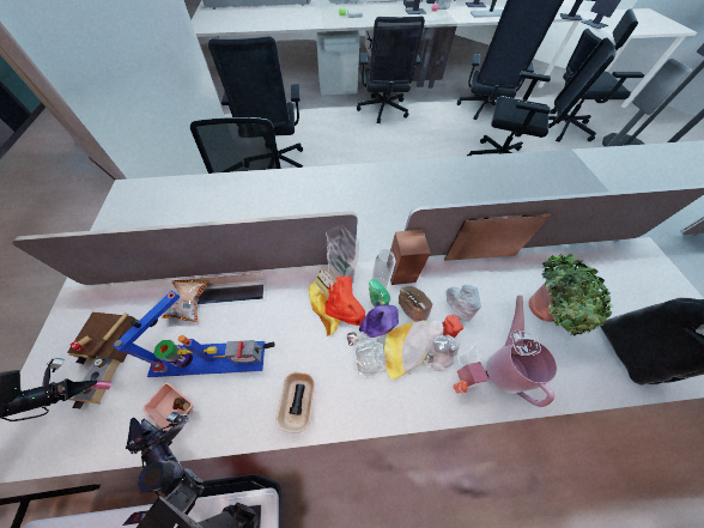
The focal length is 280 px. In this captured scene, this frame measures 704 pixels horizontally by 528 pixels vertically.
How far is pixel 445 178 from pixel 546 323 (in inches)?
36.23

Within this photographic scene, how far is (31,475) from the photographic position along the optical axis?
0.81m

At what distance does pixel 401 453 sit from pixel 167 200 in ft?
6.23

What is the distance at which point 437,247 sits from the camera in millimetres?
1249

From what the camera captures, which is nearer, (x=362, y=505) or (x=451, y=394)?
(x=451, y=394)

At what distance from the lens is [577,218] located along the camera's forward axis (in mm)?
1198

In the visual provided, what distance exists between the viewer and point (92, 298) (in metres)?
1.14

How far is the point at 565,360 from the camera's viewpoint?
3.540 ft

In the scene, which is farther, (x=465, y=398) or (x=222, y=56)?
(x=222, y=56)

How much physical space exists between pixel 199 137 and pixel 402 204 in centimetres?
127.1

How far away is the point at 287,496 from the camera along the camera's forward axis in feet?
4.51

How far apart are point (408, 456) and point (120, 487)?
1535mm

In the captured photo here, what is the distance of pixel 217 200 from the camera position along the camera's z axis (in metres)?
1.49

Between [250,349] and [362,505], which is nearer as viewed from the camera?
[250,349]

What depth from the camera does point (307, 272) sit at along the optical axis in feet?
4.12

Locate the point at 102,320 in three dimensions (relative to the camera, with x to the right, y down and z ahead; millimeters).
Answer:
(-964, 217, 1013)

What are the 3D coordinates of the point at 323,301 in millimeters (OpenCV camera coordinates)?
(-122, 157, 1147)
